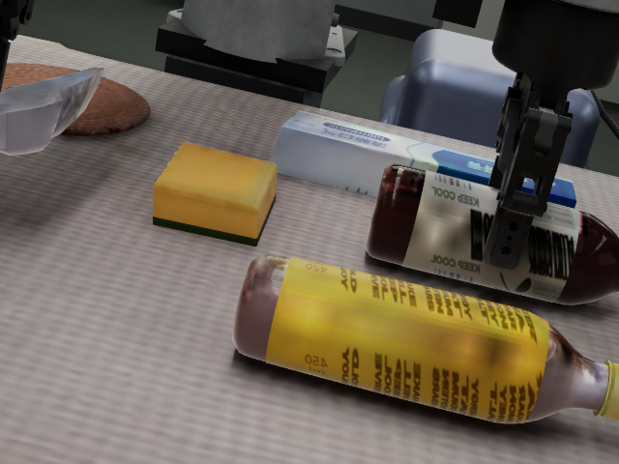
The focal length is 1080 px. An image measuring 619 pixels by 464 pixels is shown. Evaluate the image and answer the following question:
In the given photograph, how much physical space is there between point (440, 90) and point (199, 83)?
0.909 ft

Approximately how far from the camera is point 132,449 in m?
0.471

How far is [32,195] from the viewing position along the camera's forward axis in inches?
27.15

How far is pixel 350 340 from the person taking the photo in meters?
0.524

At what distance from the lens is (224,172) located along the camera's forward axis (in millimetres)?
715

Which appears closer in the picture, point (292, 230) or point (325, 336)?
point (325, 336)

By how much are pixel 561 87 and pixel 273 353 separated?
0.234 m

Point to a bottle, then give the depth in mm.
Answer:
(511, 387), 519 mm

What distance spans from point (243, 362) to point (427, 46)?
722mm

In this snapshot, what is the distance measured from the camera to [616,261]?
2.212 feet

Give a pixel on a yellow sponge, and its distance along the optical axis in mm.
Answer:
(238, 215), 676 mm

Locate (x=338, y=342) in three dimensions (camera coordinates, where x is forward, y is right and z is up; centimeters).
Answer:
(52.5, 1.4, -5.4)

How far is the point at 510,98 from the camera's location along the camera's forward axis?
65.1 centimetres

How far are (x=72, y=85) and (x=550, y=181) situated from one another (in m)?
0.287

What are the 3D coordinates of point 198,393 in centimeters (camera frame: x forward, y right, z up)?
(52.1, -5.3, -7.8)

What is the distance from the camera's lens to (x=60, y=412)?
48.6cm

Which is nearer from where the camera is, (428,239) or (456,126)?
(428,239)

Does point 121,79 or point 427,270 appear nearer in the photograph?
point 427,270

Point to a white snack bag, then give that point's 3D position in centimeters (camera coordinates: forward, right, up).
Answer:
[60, 100], at (60.6, -13.9, 7.4)

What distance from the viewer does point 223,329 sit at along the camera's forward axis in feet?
1.914
